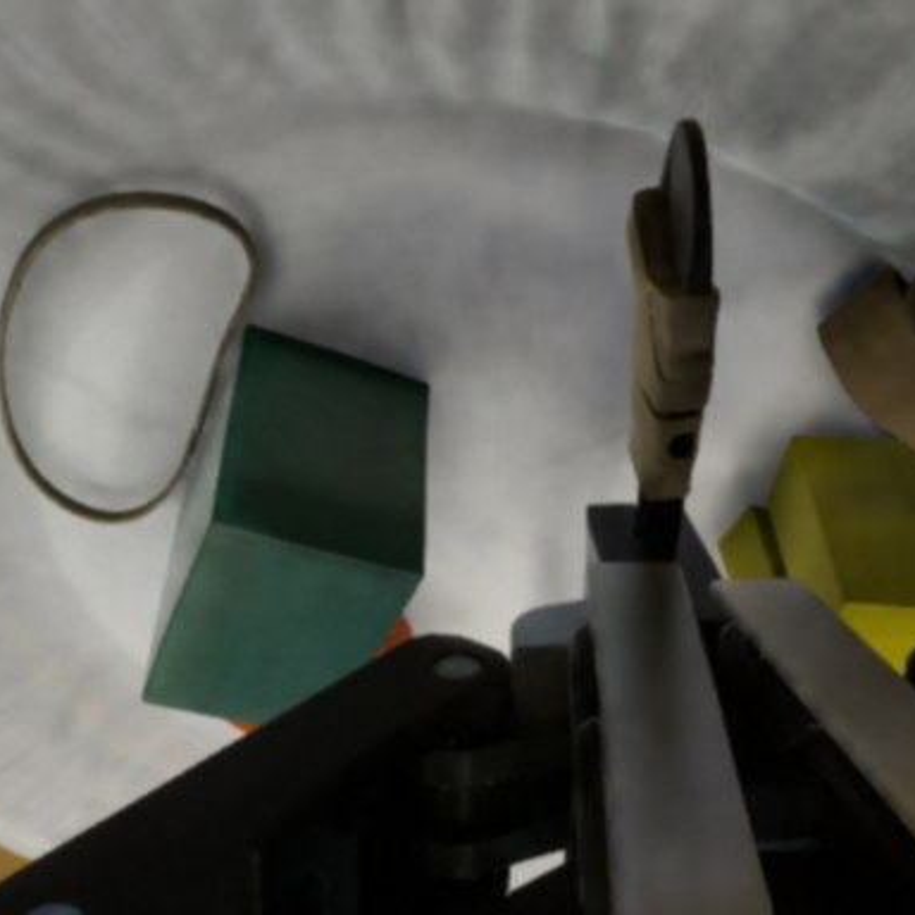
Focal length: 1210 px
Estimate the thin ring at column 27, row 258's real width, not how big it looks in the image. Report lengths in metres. Approximately 0.030 metres.
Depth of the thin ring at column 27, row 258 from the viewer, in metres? The depth is 0.153 metres.
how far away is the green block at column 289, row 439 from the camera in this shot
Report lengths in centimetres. The camera is 15.5 centimetres from the green block at column 289, row 439.
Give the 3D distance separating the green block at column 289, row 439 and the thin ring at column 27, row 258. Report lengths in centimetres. Somewhere around 4.0 centimetres.
